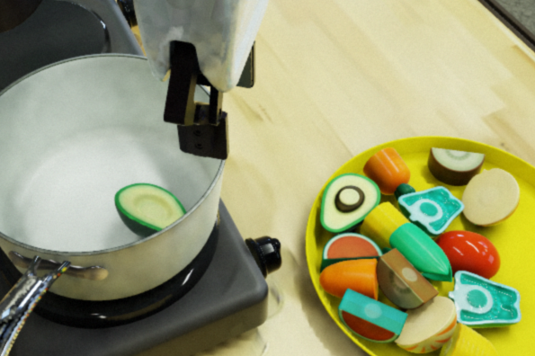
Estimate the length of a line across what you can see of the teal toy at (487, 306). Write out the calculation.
Real size ≈ 5.9 cm
Edge pixels: (448, 292), (521, 318)
Apparent size = √((521 - 448)² + (318 - 292)²) = 77 px
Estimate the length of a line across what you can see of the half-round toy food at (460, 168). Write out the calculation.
Real size ≈ 4.9 cm
Edge pixels: (427, 164), (480, 171)
Apparent size = √((480 - 427)² + (171 - 164)²) = 53 px
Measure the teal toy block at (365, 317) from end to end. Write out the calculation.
Real size ≈ 5.1 cm
Edge pixels: (339, 306), (401, 333)
Apparent size = √((401 - 339)² + (333 - 306)²) = 68 px
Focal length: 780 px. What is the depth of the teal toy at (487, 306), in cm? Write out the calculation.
Depth = focal length · real size / apparent size = 780 · 5.9 / 77 = 59.8 cm
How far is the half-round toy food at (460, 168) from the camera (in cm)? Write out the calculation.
Depth = focal length · real size / apparent size = 780 · 4.9 / 53 = 72.1 cm
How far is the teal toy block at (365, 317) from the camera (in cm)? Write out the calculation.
Depth = focal length · real size / apparent size = 780 · 5.1 / 68 = 58.5 cm
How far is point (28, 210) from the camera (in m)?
0.603
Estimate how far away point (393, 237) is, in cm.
64.3
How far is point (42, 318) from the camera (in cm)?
56.4
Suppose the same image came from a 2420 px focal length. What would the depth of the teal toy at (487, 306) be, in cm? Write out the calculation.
Depth = focal length · real size / apparent size = 2420 · 5.9 / 77 = 185.4 cm
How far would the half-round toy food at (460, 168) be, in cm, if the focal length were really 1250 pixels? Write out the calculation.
Depth = focal length · real size / apparent size = 1250 · 4.9 / 53 = 115.6 cm
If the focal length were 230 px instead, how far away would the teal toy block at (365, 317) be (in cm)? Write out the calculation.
Depth = focal length · real size / apparent size = 230 · 5.1 / 68 = 17.2 cm
